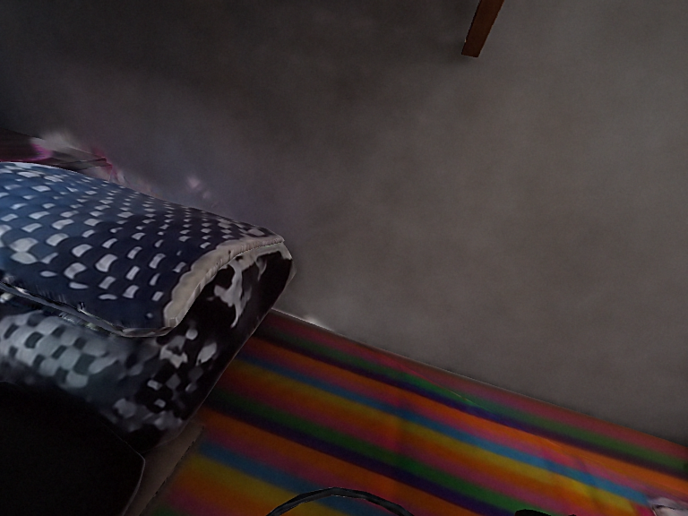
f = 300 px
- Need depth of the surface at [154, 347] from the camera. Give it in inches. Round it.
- 16 inches
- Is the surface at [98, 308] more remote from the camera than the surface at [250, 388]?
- no
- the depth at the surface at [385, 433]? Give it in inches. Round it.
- 20 inches
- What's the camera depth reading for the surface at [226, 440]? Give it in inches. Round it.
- 17 inches
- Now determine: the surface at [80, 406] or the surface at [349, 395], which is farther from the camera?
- the surface at [349, 395]
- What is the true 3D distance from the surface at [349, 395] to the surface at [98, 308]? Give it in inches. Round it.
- 16 inches
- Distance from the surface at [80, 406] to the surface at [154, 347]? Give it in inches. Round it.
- 4 inches
